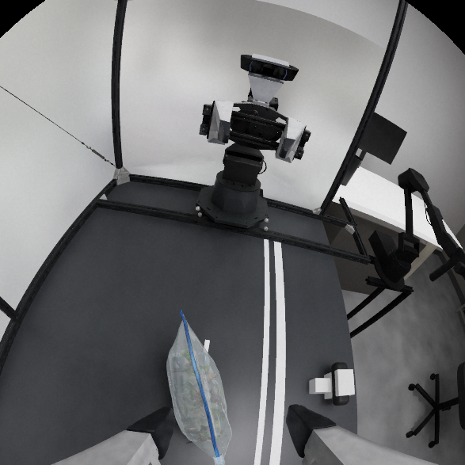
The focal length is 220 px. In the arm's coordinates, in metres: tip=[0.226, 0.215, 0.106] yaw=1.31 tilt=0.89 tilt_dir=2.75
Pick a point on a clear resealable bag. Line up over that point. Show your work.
Clear resealable bag: at (207, 414)
Spot straight below the gripper: (208, 411)
Error right in the image ≈ -0.001 m
Error up in the image ≈ -0.003 m
Image right, in the arm's axes = (cos(yaw), sin(yaw)) = (cos(1.31), sin(1.31)) = (0.258, 0.966)
Image up, in the arm's axes = (-sin(yaw), cos(yaw)) = (-0.966, 0.258)
Move = error right × image right + error up × image up = -0.001 × (0.258, 0.966) + (-0.003) × (-0.966, 0.258) = (0.003, -0.002) m
New position = tip + move = (0.226, 0.215) + (0.003, -0.002) = (0.229, 0.213) m
Distance to move = √(0.003² + (-0.002)²) = 0.004 m
Lined up before moving (within 0.02 m)? 0.004 < 0.02, so yes
